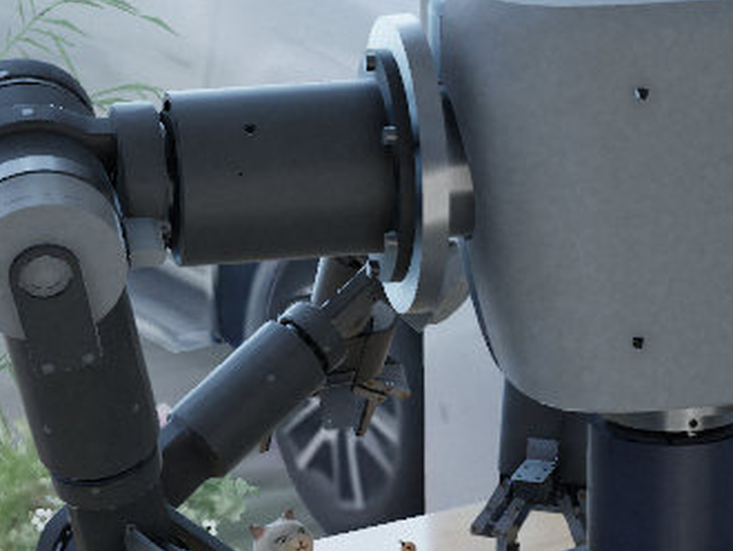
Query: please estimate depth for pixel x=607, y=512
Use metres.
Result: 1.84
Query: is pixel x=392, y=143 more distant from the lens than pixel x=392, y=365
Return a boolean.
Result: false
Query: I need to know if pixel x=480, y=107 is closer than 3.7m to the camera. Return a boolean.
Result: true
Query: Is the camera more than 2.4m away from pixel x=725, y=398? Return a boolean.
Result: false
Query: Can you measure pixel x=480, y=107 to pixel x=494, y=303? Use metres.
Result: 0.13
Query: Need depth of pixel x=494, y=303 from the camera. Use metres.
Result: 1.77
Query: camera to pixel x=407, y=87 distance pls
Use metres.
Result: 1.71
